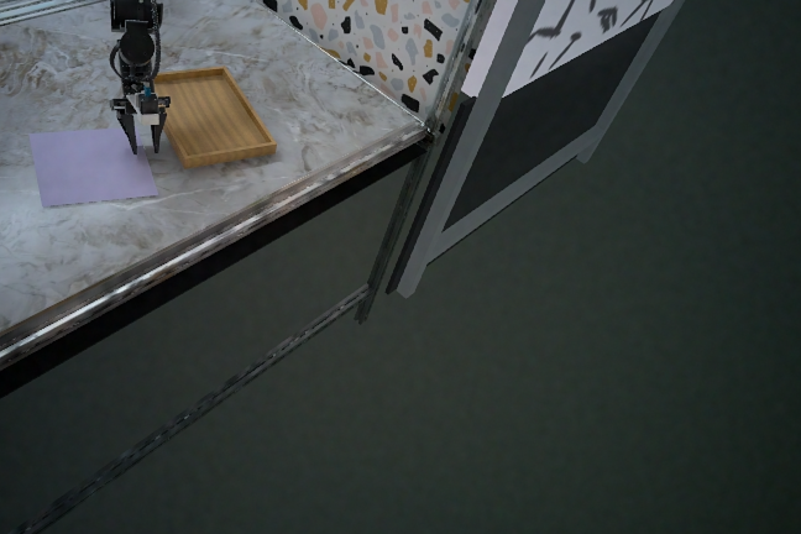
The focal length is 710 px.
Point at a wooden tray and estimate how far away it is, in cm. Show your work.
Location: (203, 157)
Edge pixels: (189, 161), (276, 147)
Apparent size = √((276 − 189)² + (161 − 147)²) = 88 px
Physical size ≈ 18.0 cm
Depth = focal length × physical size / apparent size = 710 × 18.0 / 88 = 145.2 cm
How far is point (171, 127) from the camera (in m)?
1.382
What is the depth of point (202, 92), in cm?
150.7
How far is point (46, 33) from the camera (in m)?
1.530
